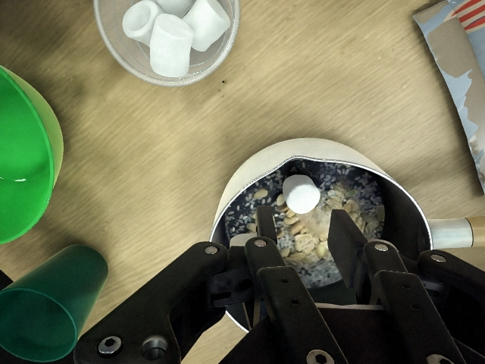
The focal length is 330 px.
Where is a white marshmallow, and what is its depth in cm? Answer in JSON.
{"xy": [163, 43], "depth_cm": 21.4}
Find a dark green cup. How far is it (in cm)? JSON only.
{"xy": [37, 309], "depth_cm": 30.9}
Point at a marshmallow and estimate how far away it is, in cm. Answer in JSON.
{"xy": [304, 199], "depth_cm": 26.7}
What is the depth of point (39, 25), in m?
0.267
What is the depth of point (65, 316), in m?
0.317
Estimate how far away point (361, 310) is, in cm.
9.2
